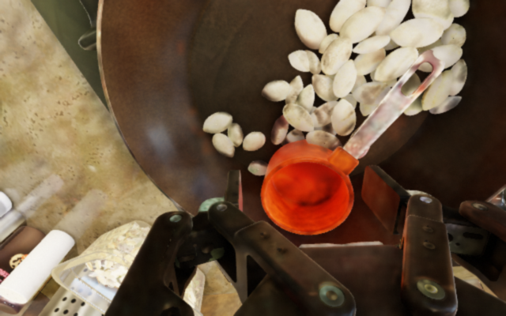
(1) The spot at pixel (21,186): lateral and vertical shift needed to align the TCP?
Solution: 325 millimeters to the left, 93 millimeters down
(2) You're trying to reach the white spice jar at (23,284). Move left or right?
Solution: Left
(3) What's the left-right and up-down distance between where the gripper is pointing and the spot at pixel (215,89)?
Solution: 51 millimeters to the left, 50 millimeters up
(4) How far ahead of the fingertips is the measuring cup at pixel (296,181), measured along the gripper's pointing direction?
Solution: 15 millimeters
(5) what's the in-plane offset to the spot at pixel (191,1) from the tool tip's line
Solution: 60 millimeters to the left, 95 millimeters up
